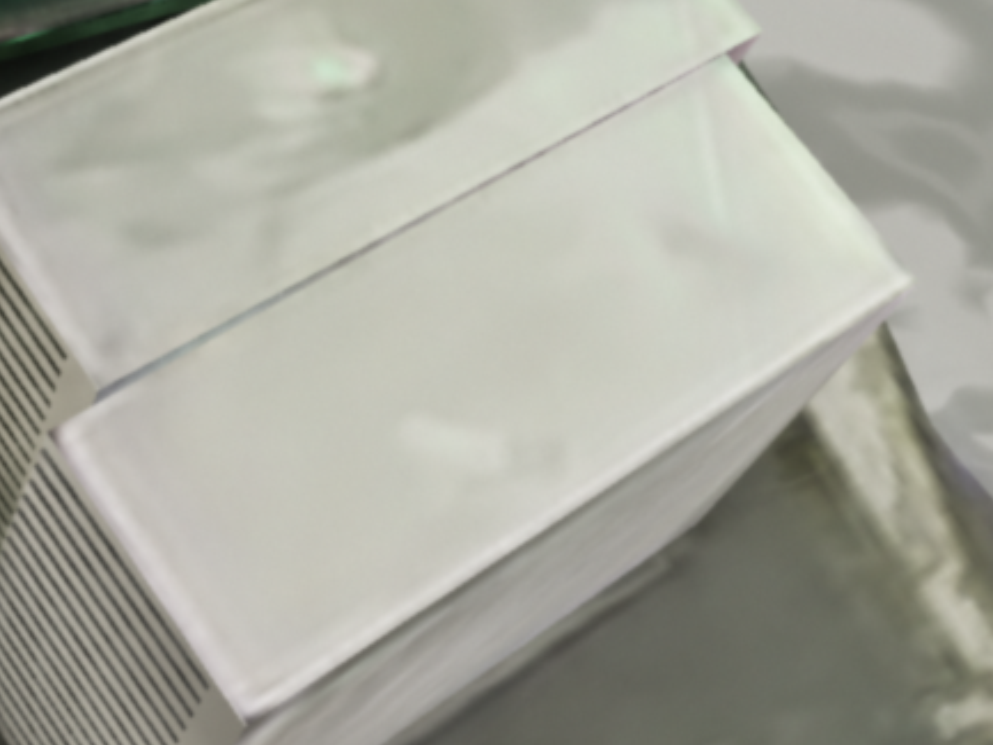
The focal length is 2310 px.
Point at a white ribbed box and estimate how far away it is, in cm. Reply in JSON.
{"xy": [503, 482], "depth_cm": 39.8}
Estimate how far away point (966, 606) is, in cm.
54.9
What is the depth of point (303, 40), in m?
0.439
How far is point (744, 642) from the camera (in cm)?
52.8
